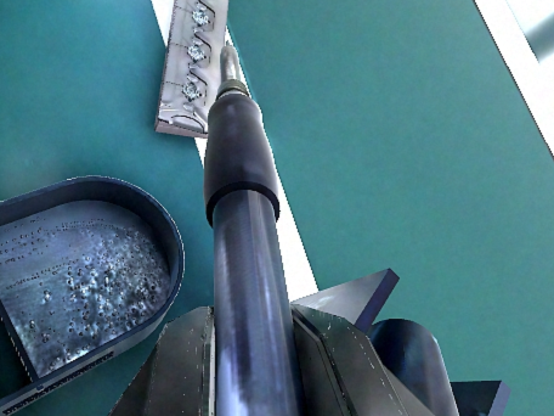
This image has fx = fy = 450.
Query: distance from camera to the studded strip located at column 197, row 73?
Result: 11.0 in.
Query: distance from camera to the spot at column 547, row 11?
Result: 22.4 in.
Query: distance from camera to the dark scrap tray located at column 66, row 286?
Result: 8.1 in.
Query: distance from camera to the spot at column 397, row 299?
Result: 11.8 in.
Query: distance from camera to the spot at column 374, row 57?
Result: 15.4 in.
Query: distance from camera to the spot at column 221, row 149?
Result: 5.0 in.
